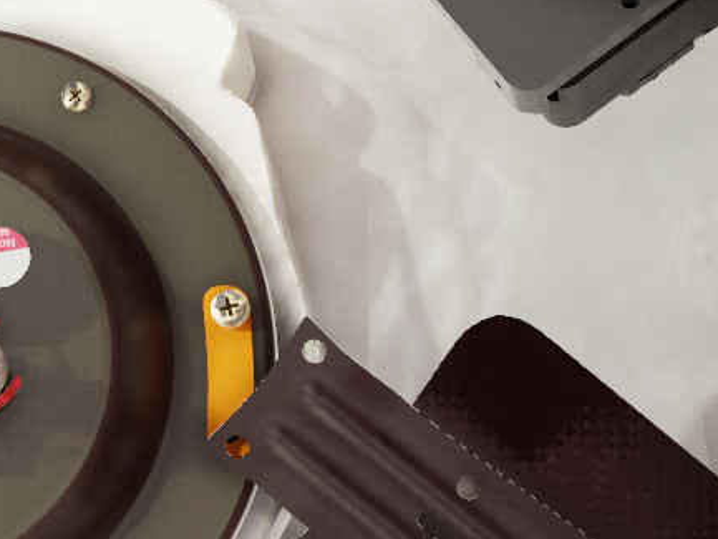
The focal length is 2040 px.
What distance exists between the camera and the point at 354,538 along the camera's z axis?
527 millimetres

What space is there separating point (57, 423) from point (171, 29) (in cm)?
11.7

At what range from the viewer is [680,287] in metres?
0.601

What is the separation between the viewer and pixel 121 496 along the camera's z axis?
0.529 m

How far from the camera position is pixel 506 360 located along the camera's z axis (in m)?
0.534

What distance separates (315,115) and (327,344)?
112mm

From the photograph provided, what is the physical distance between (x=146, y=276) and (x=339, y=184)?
0.093m

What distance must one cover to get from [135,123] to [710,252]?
17.6 cm

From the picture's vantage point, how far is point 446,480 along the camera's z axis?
52.6 centimetres

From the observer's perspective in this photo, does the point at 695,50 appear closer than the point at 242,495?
No

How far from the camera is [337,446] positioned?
52.6cm

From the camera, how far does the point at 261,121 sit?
615 mm

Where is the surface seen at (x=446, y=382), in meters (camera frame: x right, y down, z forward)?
(0.023, 0.029, 0.530)

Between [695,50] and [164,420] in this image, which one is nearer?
[164,420]

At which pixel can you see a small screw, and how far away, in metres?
(237, 310), 0.531 metres

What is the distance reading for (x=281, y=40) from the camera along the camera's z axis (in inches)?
24.34

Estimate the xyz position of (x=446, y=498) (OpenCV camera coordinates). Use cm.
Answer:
(2.3, 5.9, 52.5)
